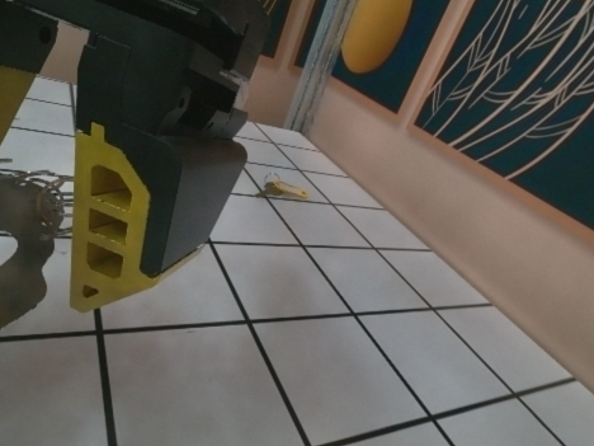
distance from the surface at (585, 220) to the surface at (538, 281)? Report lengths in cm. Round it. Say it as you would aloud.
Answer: eight centimetres
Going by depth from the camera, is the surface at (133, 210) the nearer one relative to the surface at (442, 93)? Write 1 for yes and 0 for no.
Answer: 1
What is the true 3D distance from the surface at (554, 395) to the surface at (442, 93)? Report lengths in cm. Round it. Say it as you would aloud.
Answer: forty-one centimetres
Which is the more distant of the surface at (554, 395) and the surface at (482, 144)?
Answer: the surface at (482, 144)
